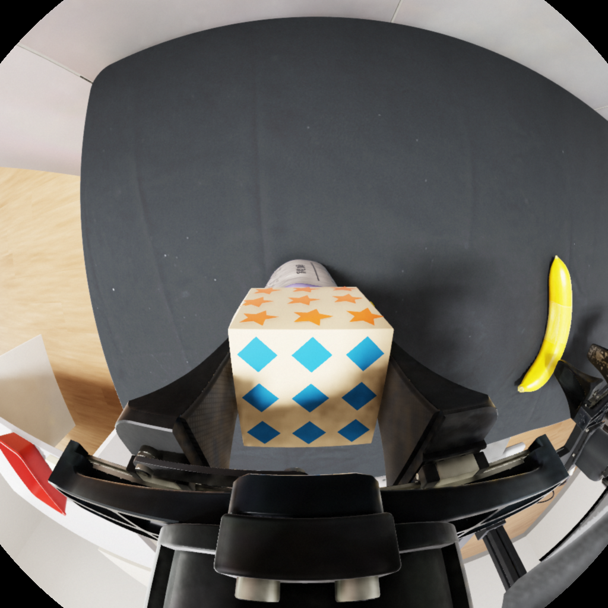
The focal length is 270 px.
> What's the distance from my viewpoint to the spot at [490, 110]?
A. 14 cm
B. 19 cm
B
> What's the distance from my viewpoint to the spot at [396, 295]?
A. 10 cm
B. 25 cm
C. 16 cm
D. 40 cm
B
> What's the distance from my viewpoint to the patterned cube located at [317, 347]?
A. 25 cm
B. 15 cm
C. 9 cm
C
> What's the distance from my viewpoint to the yellow banana located at [563, 286]?
A. 11 cm
B. 22 cm
B
> What's the distance from my viewpoint to the spot at [410, 287]?
A. 25 cm
B. 114 cm
C. 42 cm
D. 69 cm
A
